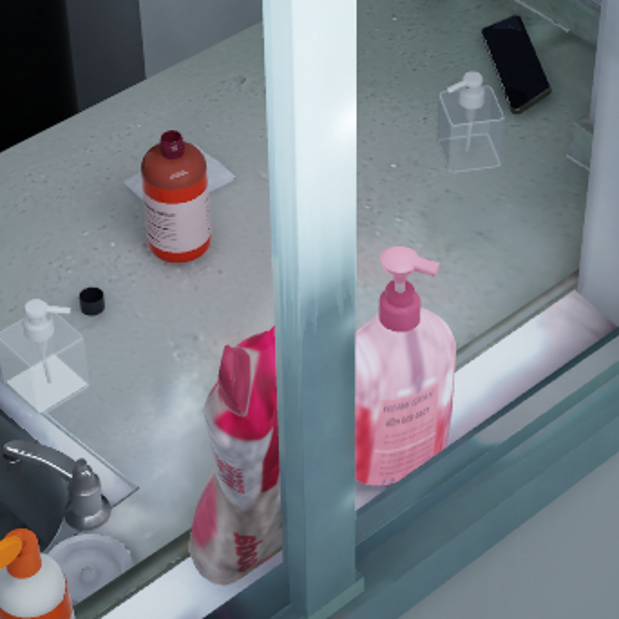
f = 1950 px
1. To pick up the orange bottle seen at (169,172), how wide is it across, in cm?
7 centimetres.
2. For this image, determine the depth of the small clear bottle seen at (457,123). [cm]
220 centimetres.
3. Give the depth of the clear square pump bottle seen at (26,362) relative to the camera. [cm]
190 centimetres.
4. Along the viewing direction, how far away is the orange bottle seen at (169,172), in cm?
204 centimetres.
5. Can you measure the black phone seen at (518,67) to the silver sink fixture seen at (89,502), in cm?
82 centimetres.
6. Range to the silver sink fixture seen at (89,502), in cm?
182 centimetres.
